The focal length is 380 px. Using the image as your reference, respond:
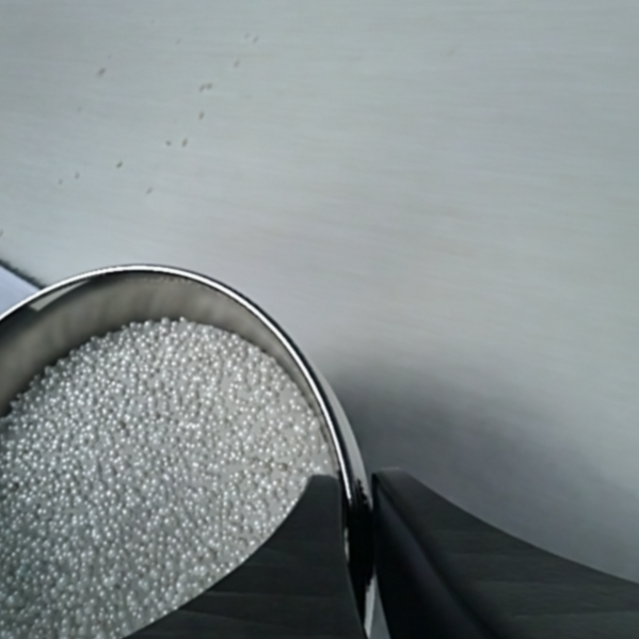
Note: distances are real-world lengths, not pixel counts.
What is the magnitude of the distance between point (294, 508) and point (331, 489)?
0.012 meters

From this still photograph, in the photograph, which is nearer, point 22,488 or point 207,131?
point 22,488

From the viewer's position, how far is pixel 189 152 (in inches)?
9.88

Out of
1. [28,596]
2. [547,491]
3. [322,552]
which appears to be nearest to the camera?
[322,552]

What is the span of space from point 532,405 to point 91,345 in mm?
169

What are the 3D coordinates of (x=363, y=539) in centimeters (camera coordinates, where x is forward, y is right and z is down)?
(6.8, 0.8, 4.0)

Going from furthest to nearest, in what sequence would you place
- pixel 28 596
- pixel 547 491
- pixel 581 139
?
pixel 581 139
pixel 547 491
pixel 28 596

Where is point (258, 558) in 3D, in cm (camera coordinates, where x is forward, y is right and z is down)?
(4.6, -0.7, 2.9)

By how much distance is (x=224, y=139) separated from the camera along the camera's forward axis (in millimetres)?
246

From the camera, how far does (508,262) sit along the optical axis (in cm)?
17.4

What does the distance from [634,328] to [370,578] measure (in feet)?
0.491

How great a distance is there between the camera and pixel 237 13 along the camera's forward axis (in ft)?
0.925

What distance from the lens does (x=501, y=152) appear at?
7.56 inches

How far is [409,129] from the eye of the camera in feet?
0.692

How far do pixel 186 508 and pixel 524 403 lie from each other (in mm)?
133

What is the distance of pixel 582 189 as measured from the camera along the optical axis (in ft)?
0.576

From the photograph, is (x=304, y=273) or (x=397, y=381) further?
(x=304, y=273)

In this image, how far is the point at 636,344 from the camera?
5.94 inches

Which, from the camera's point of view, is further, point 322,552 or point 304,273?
point 304,273

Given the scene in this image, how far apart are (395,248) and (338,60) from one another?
0.457 feet

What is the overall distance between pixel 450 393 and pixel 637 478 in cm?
7.1

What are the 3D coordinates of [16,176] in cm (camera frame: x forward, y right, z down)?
(29.2, -23.0, -10.8)

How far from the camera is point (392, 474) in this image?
78 millimetres
